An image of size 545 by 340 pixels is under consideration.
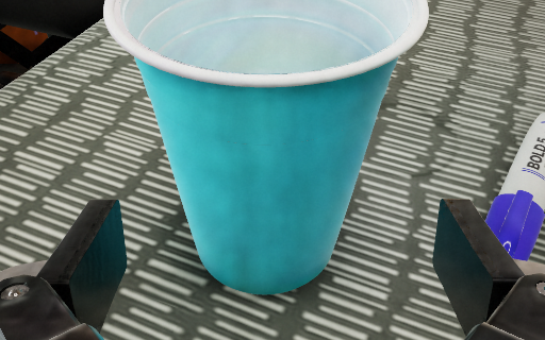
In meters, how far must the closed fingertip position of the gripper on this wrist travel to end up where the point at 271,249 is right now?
0.041

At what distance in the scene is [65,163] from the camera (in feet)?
0.910

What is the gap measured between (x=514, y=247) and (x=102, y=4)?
60.6 centimetres

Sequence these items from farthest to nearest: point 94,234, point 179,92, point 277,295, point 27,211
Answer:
point 27,211 > point 277,295 > point 179,92 > point 94,234

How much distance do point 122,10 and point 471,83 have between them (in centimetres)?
24.6

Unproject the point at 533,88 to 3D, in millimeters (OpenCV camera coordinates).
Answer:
(164, -51, 334)

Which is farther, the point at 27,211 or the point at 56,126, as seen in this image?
the point at 56,126

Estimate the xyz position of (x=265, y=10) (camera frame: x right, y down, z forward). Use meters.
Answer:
(-0.003, -0.063, 0.210)

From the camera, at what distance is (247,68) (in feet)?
0.733

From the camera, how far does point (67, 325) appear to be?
89mm

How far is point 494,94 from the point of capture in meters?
0.329

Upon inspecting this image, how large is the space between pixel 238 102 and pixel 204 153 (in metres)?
0.028

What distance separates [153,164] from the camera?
0.913 feet

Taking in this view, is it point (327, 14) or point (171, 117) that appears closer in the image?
point (171, 117)

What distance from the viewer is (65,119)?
30.5cm

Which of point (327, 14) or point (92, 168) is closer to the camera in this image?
point (327, 14)

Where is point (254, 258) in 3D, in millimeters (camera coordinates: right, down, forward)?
(-7, 33, 198)

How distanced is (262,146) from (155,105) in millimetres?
37

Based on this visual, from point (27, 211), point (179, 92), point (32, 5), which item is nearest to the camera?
point (179, 92)

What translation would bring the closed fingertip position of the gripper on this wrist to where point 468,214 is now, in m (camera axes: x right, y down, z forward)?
(0.046, -0.001, -0.025)

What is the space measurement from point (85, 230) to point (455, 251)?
8.8 centimetres

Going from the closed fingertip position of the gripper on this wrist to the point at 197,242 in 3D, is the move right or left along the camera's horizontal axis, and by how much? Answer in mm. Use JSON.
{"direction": "left", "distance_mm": 33}

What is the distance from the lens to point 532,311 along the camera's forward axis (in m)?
0.093

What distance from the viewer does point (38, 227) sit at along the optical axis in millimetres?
245

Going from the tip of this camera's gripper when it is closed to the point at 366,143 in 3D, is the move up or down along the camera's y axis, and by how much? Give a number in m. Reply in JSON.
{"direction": "up", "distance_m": 0.021}

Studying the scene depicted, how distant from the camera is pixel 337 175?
17.6 cm

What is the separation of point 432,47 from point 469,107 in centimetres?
7.2
